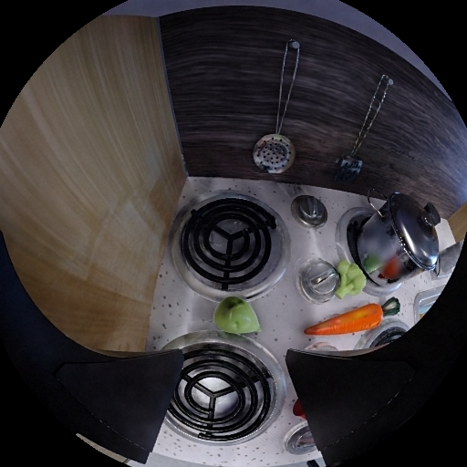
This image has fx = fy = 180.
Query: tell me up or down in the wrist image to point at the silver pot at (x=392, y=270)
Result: up
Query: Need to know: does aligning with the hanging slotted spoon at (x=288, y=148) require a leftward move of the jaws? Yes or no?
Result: no
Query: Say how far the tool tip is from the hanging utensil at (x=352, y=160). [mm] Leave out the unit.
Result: 246
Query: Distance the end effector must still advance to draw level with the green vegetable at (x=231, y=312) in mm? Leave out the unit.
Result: 41
